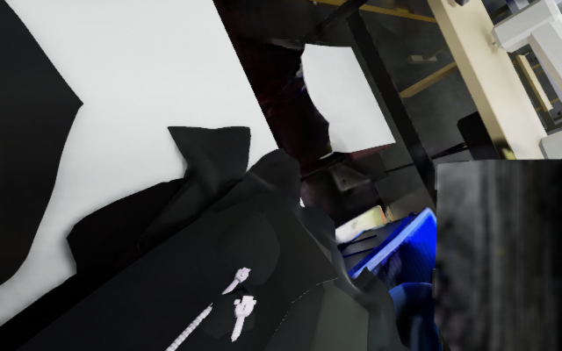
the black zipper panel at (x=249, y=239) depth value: 350 mm
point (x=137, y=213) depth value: 330 mm
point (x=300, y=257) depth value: 369 mm
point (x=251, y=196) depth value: 386 mm
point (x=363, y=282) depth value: 448 mm
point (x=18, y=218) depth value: 269 mm
